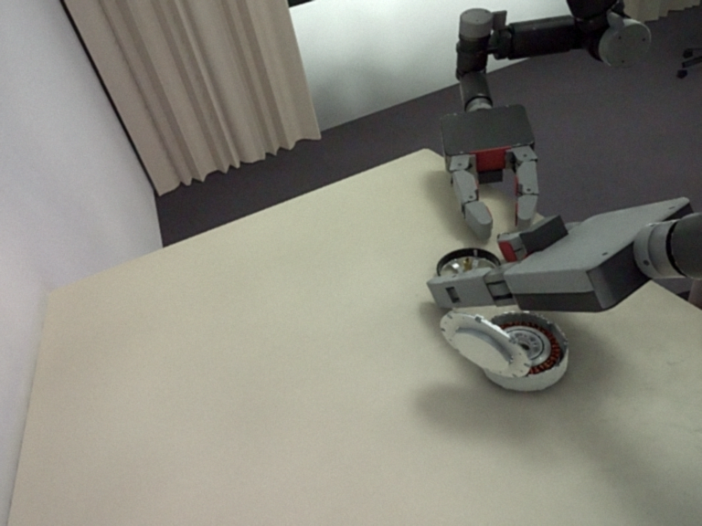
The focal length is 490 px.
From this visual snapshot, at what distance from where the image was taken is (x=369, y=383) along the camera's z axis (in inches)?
22.50

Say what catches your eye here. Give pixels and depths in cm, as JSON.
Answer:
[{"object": "motor housing", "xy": [501, 352], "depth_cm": 45.8}, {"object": "silver spoked rotor", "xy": [454, 257], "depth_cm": 70.7}]

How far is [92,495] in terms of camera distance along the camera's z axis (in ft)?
1.724

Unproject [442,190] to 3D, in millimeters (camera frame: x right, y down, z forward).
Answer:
(166, -131, 890)

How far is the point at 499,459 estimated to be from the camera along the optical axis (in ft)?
1.532

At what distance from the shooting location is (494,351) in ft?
1.509

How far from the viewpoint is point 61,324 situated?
792 mm

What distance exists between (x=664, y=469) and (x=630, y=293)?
0.540 ft

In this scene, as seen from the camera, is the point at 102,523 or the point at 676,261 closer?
the point at 676,261

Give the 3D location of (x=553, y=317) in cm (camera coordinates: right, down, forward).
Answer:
(24.5, 6.6, 59.6)

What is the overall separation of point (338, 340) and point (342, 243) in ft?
0.732

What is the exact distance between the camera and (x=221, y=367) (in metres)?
0.641

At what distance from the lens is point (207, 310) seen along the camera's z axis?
2.447 ft

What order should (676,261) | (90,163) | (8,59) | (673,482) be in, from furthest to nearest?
1. (90,163)
2. (8,59)
3. (673,482)
4. (676,261)

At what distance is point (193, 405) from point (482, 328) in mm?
361

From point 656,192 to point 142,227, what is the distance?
7.358 ft

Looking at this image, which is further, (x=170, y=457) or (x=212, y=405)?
(x=212, y=405)

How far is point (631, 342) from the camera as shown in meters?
0.543
